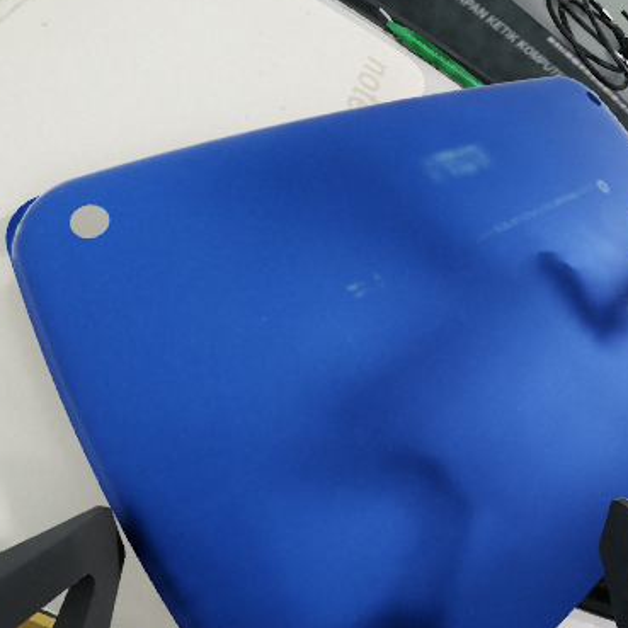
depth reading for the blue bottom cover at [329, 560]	109 mm
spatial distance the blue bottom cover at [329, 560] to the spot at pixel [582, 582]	69 mm
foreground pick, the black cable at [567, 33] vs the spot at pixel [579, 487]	the spot at pixel [579, 487]
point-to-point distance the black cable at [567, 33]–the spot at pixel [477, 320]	243 mm
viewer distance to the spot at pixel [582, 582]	122 mm
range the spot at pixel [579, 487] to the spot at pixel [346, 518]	67 mm
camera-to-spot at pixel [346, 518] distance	114 mm
